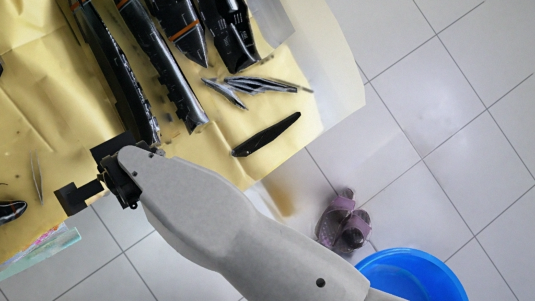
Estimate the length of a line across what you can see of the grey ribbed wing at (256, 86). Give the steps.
True size ≈ 14.8 cm
Edges: (227, 84), (297, 90)
Size in the image = √((297 − 227)² + (90 − 84)²) = 70 px
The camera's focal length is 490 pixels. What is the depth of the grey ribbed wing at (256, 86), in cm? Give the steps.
Depth = focal length × true size ÷ size in the image = 490 × 14.8 ÷ 70 = 103.6 cm
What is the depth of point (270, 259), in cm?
54.2
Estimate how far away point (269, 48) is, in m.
0.965
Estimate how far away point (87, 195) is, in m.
0.704
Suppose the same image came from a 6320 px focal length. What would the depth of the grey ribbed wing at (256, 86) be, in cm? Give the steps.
Depth = focal length × true size ÷ size in the image = 6320 × 14.8 ÷ 70 = 1336.2 cm
